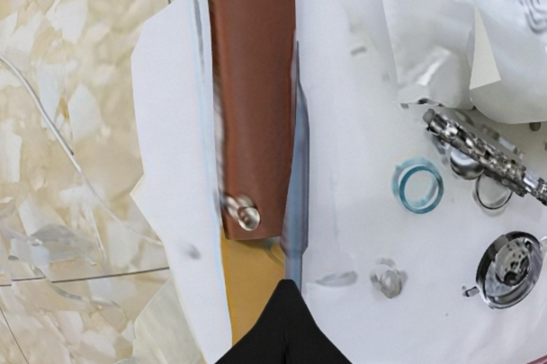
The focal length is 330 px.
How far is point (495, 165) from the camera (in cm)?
10.3
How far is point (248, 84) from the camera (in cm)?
10.2
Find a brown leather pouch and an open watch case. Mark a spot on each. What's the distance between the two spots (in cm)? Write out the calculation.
Brown leather pouch: at (261, 102), depth ~ 10.2 cm
Open watch case: at (500, 282), depth ~ 11.5 cm
Offset across the image ~ 12.5 cm
Depth offset = 11.5 - 10.2 = 1.3 cm
Straight-line distance = sqrt(offset across the image**2 + depth offset**2) = sqrt(12.5**2 + 1.3**2) = 12.6 cm
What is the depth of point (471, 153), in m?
0.103
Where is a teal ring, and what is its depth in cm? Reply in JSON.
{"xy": [404, 200], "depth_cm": 11.3}
